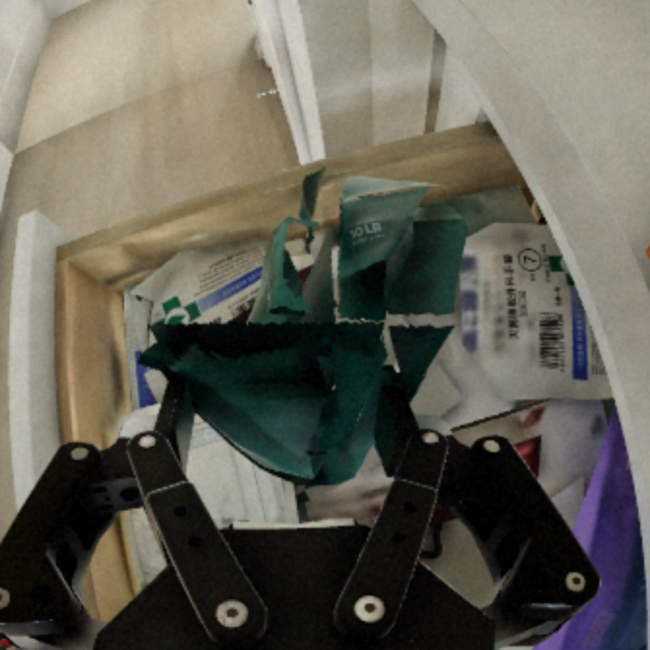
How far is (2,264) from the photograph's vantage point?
4.124 ft

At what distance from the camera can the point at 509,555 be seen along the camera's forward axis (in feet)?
0.34

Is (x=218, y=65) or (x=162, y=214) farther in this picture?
(x=218, y=65)

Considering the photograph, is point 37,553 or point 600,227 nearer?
point 37,553

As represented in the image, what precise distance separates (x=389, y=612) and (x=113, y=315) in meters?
0.34

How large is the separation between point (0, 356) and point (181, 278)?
1.28m

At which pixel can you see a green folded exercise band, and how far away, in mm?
[385,245], 132 mm

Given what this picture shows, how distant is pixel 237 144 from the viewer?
130.1 centimetres

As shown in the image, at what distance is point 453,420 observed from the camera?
0.925 ft

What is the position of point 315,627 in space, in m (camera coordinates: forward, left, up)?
(0.071, 0.000, -0.060)

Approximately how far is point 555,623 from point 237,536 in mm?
81

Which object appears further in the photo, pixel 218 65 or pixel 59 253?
pixel 218 65

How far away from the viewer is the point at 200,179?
1271 mm

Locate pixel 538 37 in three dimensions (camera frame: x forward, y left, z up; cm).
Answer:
(16.7, -11.4, 14.0)

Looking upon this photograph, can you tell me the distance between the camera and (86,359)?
285mm

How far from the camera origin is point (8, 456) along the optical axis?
104.6cm

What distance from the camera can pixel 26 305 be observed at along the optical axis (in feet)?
0.80

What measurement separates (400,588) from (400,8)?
31.8 centimetres
